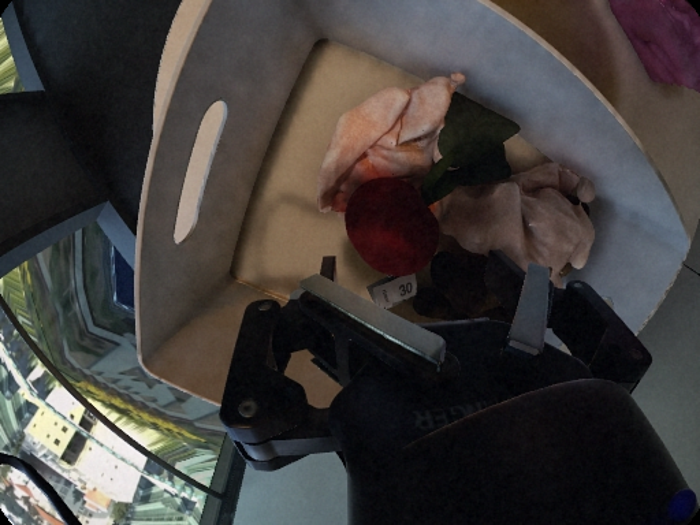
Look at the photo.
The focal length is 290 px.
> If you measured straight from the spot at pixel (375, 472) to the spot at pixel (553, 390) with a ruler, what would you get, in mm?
Around 34 mm
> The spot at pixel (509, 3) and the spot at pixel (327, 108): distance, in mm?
Around 232 mm
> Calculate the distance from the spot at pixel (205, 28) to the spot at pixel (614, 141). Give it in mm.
Around 238 mm
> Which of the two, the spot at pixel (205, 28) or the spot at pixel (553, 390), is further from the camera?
The spot at pixel (205, 28)
